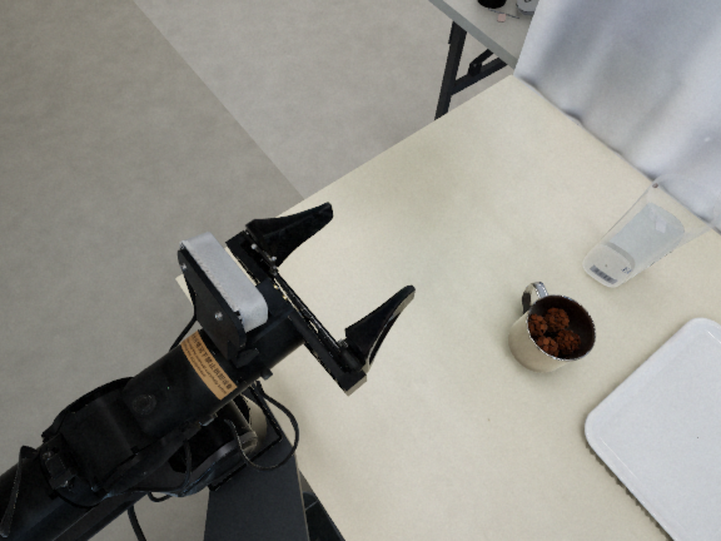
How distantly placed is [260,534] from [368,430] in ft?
0.539

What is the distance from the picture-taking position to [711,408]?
552 millimetres

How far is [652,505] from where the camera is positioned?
0.500 meters

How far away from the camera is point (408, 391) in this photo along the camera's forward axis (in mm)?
563

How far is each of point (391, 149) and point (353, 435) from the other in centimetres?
45.9

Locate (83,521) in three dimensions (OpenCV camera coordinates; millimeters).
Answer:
(-221, 200, 342)

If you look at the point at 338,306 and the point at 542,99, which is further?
the point at 542,99

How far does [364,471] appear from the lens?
0.523 metres

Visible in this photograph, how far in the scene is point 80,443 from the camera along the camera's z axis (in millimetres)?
279

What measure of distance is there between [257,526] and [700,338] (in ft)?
2.031

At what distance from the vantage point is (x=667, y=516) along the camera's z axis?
1.639 feet

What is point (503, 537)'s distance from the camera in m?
0.494

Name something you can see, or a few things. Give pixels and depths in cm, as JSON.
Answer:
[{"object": "clear container", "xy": [644, 226], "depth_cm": 50.5}, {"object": "steel mug", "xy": [587, 328], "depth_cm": 53.1}, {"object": "white tray", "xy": [685, 420], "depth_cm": 54.6}]

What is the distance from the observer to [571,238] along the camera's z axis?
0.662 metres

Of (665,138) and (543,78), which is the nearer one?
(665,138)

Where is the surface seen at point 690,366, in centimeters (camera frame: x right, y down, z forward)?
(43.9, 12.7, 57.5)

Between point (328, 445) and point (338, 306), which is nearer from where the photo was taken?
point (328, 445)

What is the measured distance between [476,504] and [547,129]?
60.7 cm
